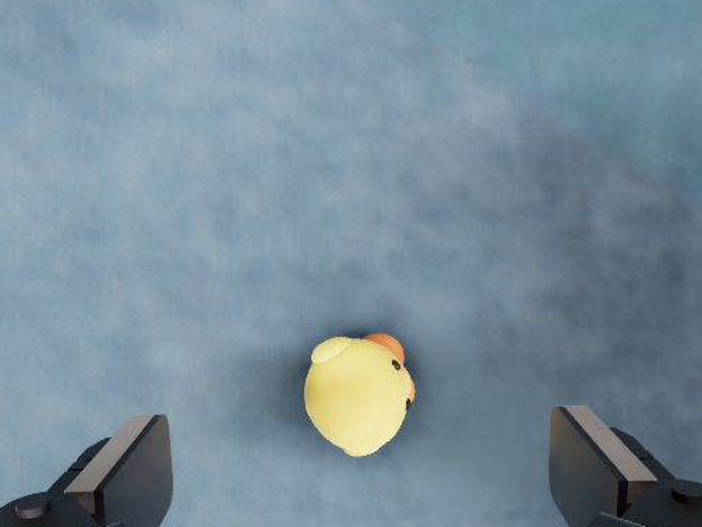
From the camera, how far is the yellow toy duck seen at (346, 372)?
17.5 centimetres
From the camera, how far is the spot at pixel (32, 189)?
19.3 centimetres
From the camera, how far is the spot at pixel (646, 390)?
20.1 centimetres
From the camera, how far is the spot at pixel (36, 14)?
18.6 centimetres
From the camera, how far is the spot at pixel (182, 242)?
19.5 centimetres
From the camera, how far is the spot at pixel (415, 259)?
19.5 centimetres
